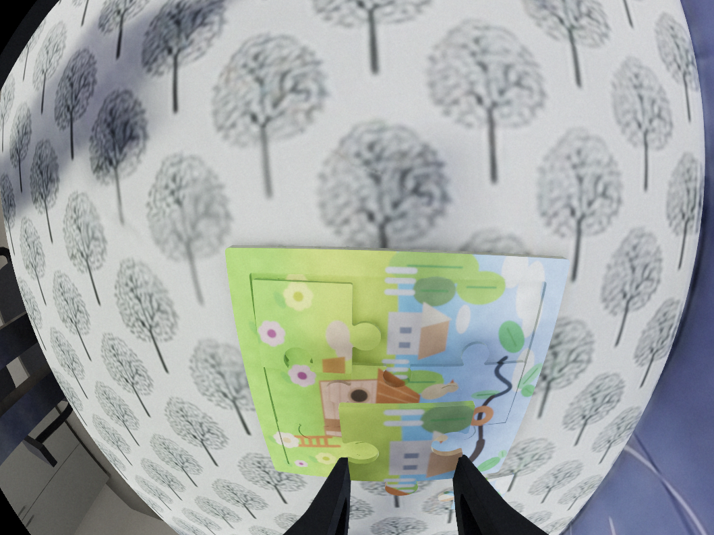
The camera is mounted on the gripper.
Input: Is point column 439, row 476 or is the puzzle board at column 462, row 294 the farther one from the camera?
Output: the puzzle board at column 462, row 294
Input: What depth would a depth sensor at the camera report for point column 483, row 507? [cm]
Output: 6.0 centimeters
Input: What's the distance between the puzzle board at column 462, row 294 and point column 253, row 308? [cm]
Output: 8.9 centimeters
